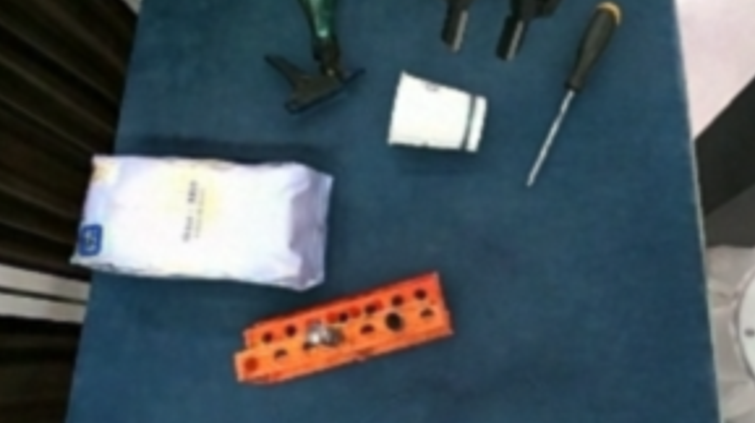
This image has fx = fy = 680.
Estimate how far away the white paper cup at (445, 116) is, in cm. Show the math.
True size ≈ 8.6 cm
Edges: (394, 107), (482, 123)
Size in the image = sqrt((482 - 394)^2 + (123 - 107)^2) = 89 px
Distance from the camera = focal length * true size / size in the image = 680 * 8.6 / 89 = 65.7 cm
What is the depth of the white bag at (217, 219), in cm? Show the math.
True size ≈ 25.0 cm
Edges: (83, 208), (326, 228)
Size in the image = sqrt((326 - 83)^2 + (228 - 208)^2) = 244 px
Distance from the camera = focal length * true size / size in the image = 680 * 25.0 / 244 = 69.7 cm
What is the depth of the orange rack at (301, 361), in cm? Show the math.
True size ≈ 18.2 cm
Edges: (235, 363), (443, 303)
Size in the image = sqrt((443 - 235)^2 + (363 - 303)^2) = 216 px
Distance from the camera = focal length * true size / size in the image = 680 * 18.2 / 216 = 57.3 cm
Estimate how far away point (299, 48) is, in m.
0.766
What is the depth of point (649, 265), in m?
0.638
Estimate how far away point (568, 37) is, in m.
0.724
